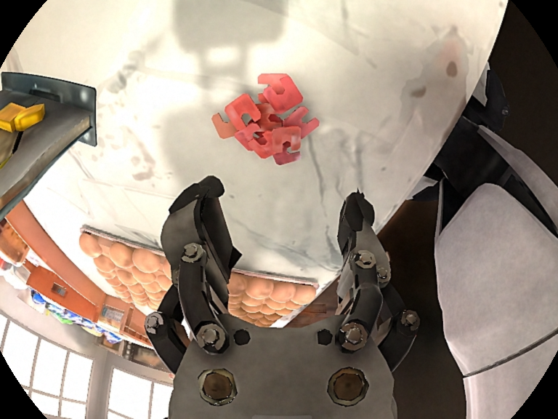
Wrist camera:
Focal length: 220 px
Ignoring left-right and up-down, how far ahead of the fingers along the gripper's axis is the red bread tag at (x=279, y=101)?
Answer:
6.1 centimetres.
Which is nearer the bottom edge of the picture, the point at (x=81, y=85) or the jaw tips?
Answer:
The jaw tips.
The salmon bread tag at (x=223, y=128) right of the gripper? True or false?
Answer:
False.
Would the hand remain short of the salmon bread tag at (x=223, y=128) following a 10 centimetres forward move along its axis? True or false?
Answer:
False.
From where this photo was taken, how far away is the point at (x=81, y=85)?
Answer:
11.4 centimetres.
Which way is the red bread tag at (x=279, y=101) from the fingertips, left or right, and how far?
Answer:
0.4 centimetres left.
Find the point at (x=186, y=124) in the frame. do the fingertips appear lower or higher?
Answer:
Lower.
